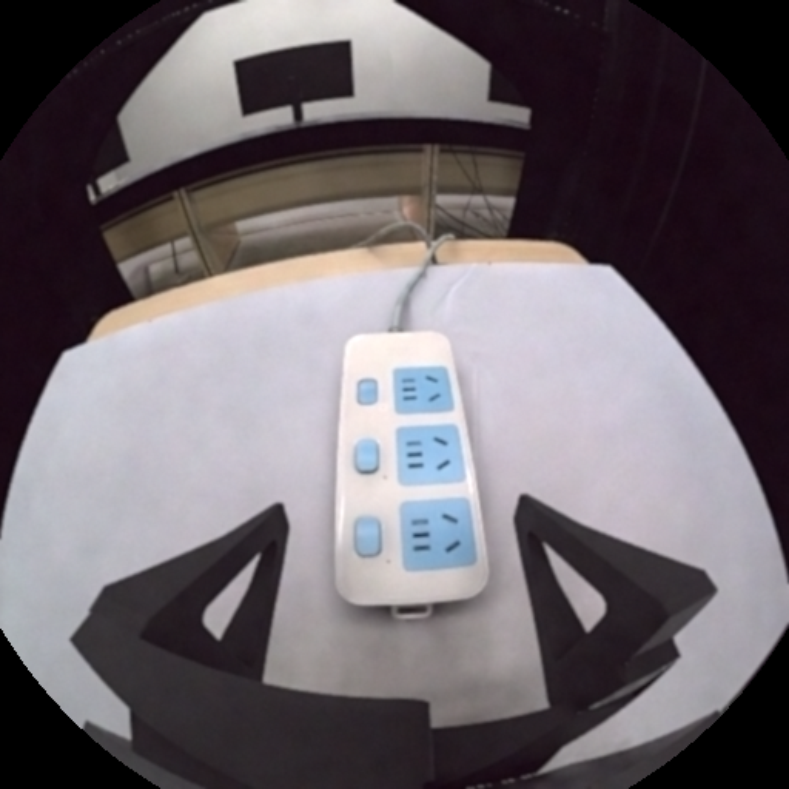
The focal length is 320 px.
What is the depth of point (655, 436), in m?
0.194
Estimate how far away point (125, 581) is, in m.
0.043
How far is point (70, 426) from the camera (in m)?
0.205
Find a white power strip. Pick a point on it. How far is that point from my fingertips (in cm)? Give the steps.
Where the fingertips would meet: at (401, 515), depth ≈ 11.2 cm
White power strip: at (413, 546), depth ≈ 13.3 cm
Forward = object depth − fingertip depth = 13.3 − 11.2 = 2.1 cm
Right of the fingertips ≈ 0.6 cm
Down from the fingertips ≈ 2.5 cm
Total distance = √(forward² + right² + down²) = √(2.1² + 0.6² + 2.5²) = 3.3 cm
